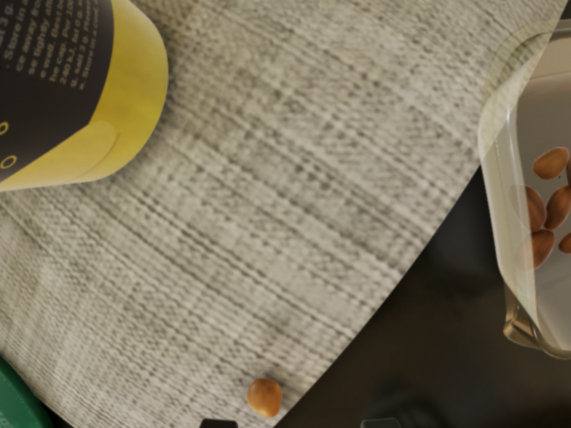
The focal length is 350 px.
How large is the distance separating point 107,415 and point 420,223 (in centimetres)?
14.0

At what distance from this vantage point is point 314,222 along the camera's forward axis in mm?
100

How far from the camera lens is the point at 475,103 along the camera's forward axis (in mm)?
93

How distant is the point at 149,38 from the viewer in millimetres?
77

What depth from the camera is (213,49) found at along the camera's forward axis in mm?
95

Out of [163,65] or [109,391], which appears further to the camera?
[109,391]

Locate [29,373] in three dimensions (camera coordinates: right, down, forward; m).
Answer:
(-0.114, 0.071, 0.117)

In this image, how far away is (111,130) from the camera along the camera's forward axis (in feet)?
0.23

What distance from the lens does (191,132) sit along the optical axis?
3.89 inches

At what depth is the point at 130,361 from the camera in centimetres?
11.1

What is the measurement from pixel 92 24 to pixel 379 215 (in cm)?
8.6

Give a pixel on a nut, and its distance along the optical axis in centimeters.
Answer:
[267, 392], 10.1 centimeters

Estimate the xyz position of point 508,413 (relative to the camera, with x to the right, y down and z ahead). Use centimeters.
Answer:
(9.0, 8.2, 10.8)

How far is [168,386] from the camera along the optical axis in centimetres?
11.1

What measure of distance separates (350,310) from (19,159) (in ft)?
0.31
